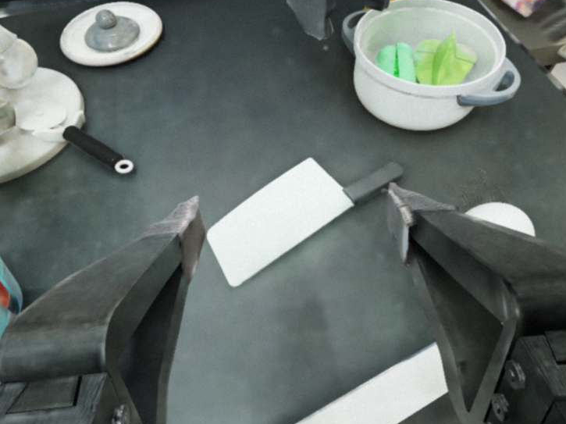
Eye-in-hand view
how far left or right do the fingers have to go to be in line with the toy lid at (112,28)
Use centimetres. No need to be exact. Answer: 16 centimetres to the left, roughly.
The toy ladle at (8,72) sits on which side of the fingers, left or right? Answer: Going by the photo, left.
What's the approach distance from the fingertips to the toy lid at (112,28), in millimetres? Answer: The toy lid at (112,28) is 310 millimetres ahead.
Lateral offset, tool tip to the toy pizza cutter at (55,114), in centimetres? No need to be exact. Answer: Just about 19 centimetres to the left.
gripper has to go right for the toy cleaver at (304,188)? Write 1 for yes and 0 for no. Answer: 1
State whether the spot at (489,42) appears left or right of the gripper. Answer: Right, judging by the image.
